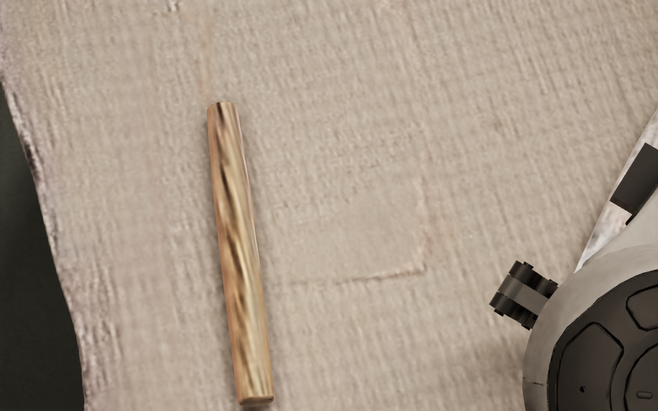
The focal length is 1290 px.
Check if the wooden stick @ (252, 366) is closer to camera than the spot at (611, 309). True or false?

false

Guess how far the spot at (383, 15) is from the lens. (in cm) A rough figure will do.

76

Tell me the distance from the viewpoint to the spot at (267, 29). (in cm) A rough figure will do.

76

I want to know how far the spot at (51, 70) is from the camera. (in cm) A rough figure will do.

74

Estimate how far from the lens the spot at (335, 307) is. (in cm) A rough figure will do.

69

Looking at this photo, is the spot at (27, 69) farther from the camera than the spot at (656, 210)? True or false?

true

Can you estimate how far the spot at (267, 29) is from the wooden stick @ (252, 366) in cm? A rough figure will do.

21

